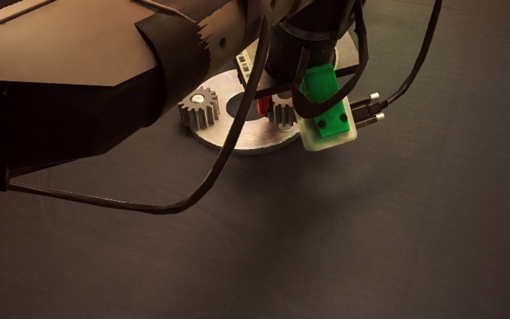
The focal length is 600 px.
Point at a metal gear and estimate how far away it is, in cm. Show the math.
Location: (188, 116)
Opposite edges: (179, 112), (218, 104)
Size in pixels = sqrt((218 - 179)**2 + (112 - 104)**2) = 40 px
Actual size ~ 4.2 cm
Distance from the camera = focal length * actual size / size in pixels = 600 * 4.2 / 40 = 63.0 cm
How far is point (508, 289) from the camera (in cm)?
48.5
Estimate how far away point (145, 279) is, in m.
0.513
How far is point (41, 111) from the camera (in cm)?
22.1
